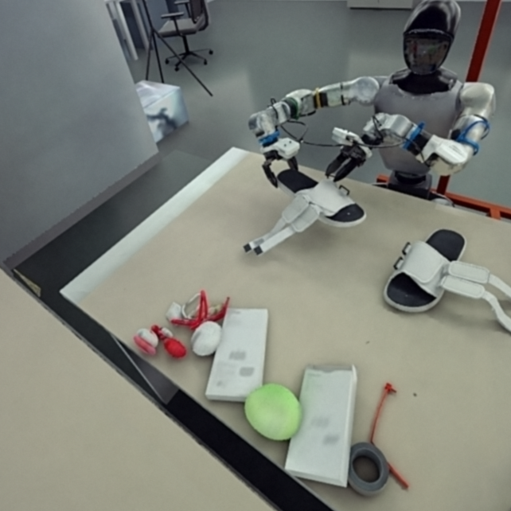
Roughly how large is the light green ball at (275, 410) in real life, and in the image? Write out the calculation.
Actual size ≈ 8.7 cm
Edge pixels: (253, 426), (295, 397)
Size in the image = √((295 − 253)² + (426 − 397)²) = 51 px
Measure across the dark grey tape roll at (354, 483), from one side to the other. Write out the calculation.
Actual size ≈ 6.0 cm
Edge pixels: (348, 467), (389, 471)
Size in the image = √((389 − 348)² + (471 − 467)²) = 41 px
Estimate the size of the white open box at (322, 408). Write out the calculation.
Actual size ≈ 19.4 cm
Edge pixels: (315, 480), (327, 365)
Size in the image = √((327 − 315)² + (480 − 365)²) = 116 px
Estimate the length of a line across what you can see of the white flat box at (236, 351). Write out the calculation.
Actual size ≈ 19.2 cm
Edge pixels: (232, 401), (240, 308)
Size in the image = √((240 − 232)² + (401 − 308)²) = 93 px
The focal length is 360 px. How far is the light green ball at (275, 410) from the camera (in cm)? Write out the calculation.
Depth = focal length × actual size ÷ size in the image = 360 × 8.7 ÷ 51 = 61.4 cm
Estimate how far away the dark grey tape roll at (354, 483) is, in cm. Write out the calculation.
Depth = focal length × actual size ÷ size in the image = 360 × 6.0 ÷ 41 = 52.7 cm
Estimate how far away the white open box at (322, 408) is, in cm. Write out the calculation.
Depth = focal length × actual size ÷ size in the image = 360 × 19.4 ÷ 116 = 60.2 cm
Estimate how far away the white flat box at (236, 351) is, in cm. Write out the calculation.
Depth = focal length × actual size ÷ size in the image = 360 × 19.2 ÷ 93 = 74.3 cm
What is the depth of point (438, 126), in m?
0.94
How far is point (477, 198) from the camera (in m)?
2.08
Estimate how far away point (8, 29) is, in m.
1.80
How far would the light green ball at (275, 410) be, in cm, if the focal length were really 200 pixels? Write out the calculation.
Depth = focal length × actual size ÷ size in the image = 200 × 8.7 ÷ 51 = 34.1 cm
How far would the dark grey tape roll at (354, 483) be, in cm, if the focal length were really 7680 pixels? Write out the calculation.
Depth = focal length × actual size ÷ size in the image = 7680 × 6.0 ÷ 41 = 1123.9 cm
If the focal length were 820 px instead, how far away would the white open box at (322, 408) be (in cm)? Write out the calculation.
Depth = focal length × actual size ÷ size in the image = 820 × 19.4 ÷ 116 = 137.1 cm
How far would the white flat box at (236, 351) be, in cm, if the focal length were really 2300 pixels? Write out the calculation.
Depth = focal length × actual size ÷ size in the image = 2300 × 19.2 ÷ 93 = 474.8 cm
